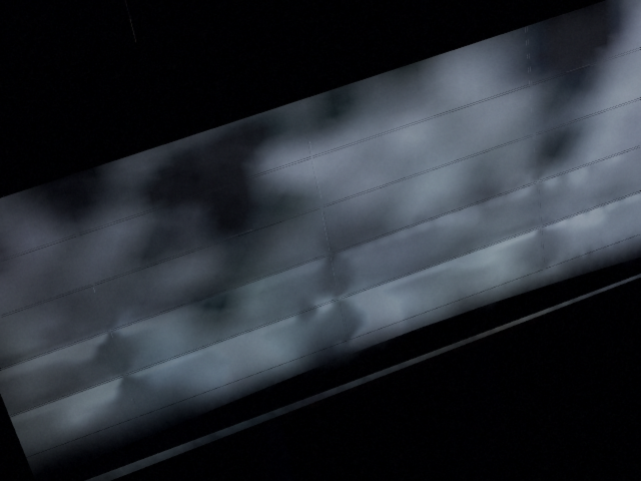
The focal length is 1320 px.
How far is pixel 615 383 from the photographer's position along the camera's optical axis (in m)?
2.956

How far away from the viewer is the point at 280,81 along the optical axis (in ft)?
7.014

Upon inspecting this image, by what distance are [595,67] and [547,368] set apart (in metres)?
0.927

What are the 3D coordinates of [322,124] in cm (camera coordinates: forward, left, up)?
(217.5, -0.2, 19.1)

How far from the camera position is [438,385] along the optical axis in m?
2.859

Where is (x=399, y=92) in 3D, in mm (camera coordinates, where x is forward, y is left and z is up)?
(2195, -131, 246)

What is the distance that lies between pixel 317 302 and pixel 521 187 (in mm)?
424

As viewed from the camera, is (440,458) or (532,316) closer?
(532,316)

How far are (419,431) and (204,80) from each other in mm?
1100

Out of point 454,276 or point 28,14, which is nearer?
point 28,14

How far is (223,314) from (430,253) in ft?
1.298

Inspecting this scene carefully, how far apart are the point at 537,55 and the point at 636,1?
19.8 cm

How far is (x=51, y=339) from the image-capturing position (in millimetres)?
2208

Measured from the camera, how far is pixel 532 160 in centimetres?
237.5

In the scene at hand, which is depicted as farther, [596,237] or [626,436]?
[626,436]

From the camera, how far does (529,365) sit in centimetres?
303.9

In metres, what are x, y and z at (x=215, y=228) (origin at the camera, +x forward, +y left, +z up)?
(2.209, 0.175, 0.019)

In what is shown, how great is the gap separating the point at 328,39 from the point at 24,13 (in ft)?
1.673

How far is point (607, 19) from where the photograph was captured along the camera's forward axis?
2269 millimetres

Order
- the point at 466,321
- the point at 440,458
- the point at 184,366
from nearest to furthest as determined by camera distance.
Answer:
the point at 184,366
the point at 466,321
the point at 440,458

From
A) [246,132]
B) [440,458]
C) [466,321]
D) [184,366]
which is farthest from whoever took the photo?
[440,458]

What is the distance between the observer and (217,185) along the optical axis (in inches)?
85.24

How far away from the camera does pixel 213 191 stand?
7.114 feet
